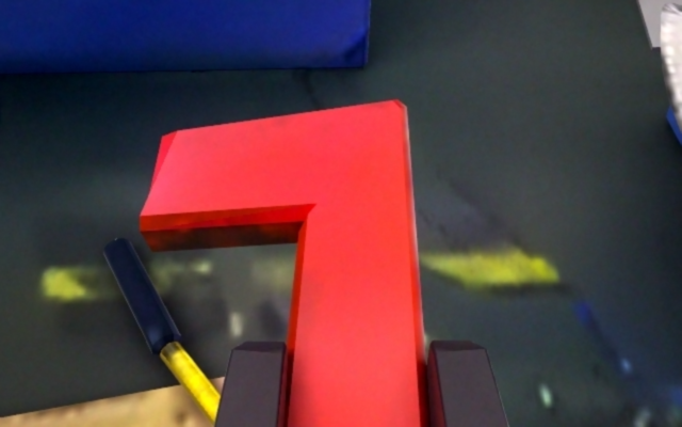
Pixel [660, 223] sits 37 cm from the camera.
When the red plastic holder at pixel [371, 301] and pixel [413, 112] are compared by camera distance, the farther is pixel [413, 112].
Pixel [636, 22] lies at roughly 49 cm from the camera.
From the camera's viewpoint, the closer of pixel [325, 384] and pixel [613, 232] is pixel [325, 384].
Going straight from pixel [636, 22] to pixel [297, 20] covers 27 cm.
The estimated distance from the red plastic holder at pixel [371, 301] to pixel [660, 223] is 33 cm.
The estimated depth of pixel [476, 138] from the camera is 42 cm.
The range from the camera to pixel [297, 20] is 44 cm.
